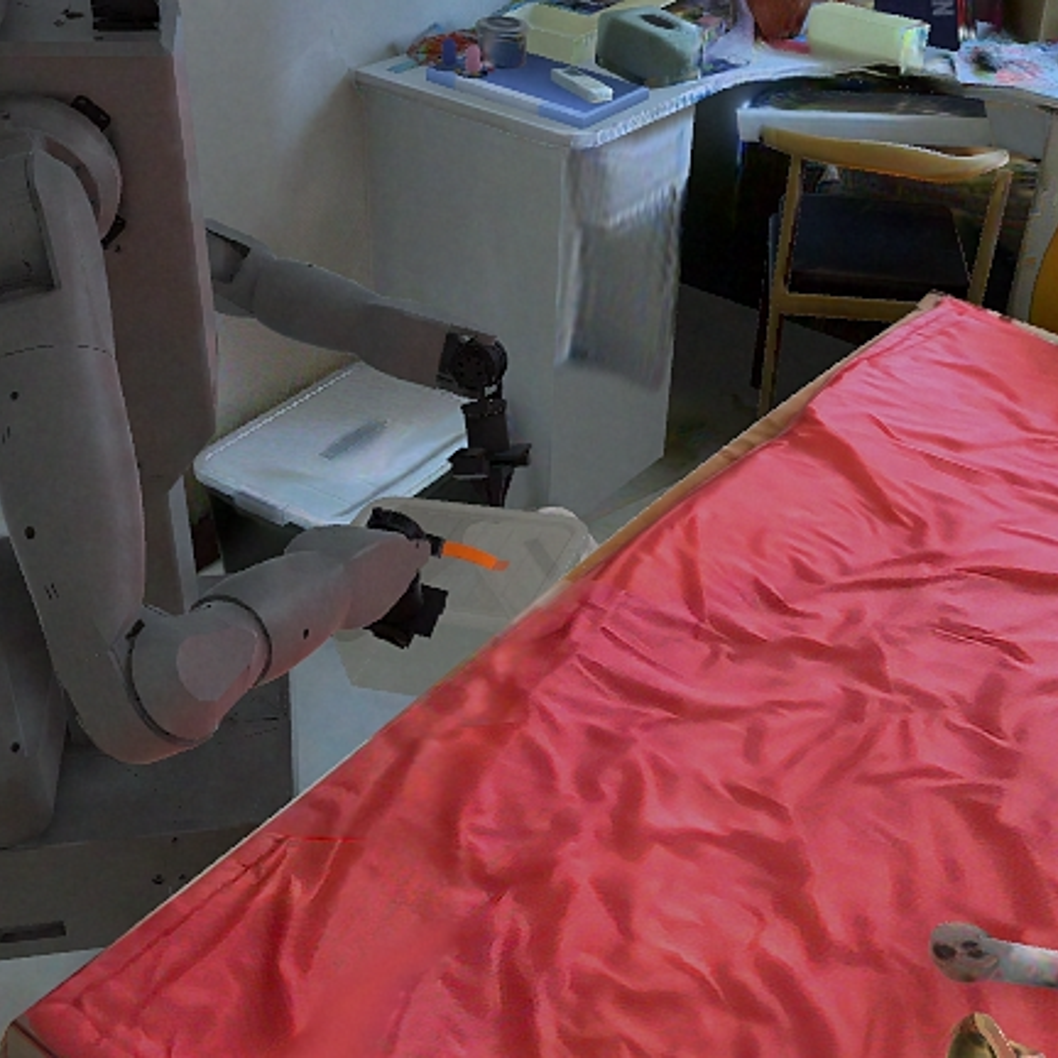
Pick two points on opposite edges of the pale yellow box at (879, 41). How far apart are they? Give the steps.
True span ≈ 21.1 cm
Edge pixels: (808, 26), (925, 52)
Span in the image = √((925 - 808)² + (52 - 26)²) = 120 px
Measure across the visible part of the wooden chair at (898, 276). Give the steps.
True span ≈ 41.2 cm
Edge pixels: (764, 273), (986, 279)
Span in the image = √((986 - 764)² + (279 - 273)²) = 222 px
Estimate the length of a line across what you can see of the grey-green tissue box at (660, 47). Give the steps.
True span ≈ 18.4 cm
Edge pixels: (595, 44), (702, 50)
Span in the image = √((702 - 595)² + (50 - 44)²) = 107 px
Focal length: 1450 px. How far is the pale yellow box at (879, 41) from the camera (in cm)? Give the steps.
Depth = focal length × true span / span in the image = 1450 × 21.1 / 120 = 255.0 cm
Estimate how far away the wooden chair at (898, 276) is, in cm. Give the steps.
Depth = focal length × true span / span in the image = 1450 × 41.2 / 222 = 269.1 cm
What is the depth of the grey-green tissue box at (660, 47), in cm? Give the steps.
Depth = focal length × true span / span in the image = 1450 × 18.4 / 107 = 249.3 cm
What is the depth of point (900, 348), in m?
2.240
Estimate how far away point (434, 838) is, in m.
1.369
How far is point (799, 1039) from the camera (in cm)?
121.5
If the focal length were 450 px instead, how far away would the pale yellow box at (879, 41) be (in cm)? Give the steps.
Depth = focal length × true span / span in the image = 450 × 21.1 / 120 = 79.1 cm
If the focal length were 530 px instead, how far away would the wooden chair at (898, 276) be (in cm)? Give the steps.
Depth = focal length × true span / span in the image = 530 × 41.2 / 222 = 98.4 cm
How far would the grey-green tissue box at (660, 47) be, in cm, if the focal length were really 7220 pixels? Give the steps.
Depth = focal length × true span / span in the image = 7220 × 18.4 / 107 = 1241.6 cm
